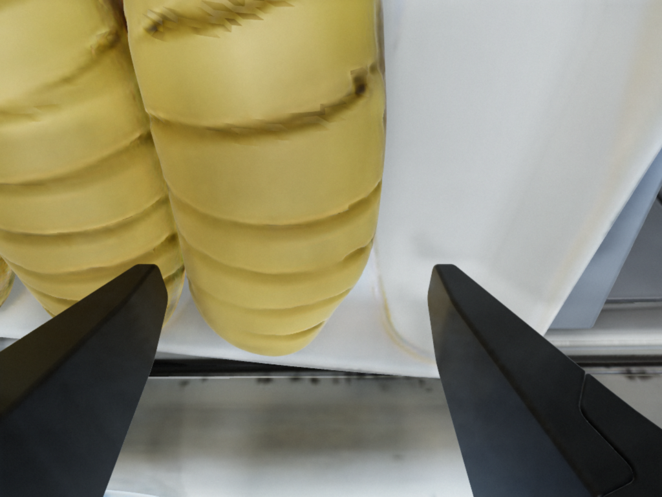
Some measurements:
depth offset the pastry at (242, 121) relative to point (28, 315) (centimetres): -7.5
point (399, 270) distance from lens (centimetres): 15.7
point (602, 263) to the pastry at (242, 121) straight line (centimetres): 13.0
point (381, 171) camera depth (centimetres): 10.6
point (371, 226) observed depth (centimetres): 11.2
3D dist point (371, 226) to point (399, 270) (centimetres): 4.9
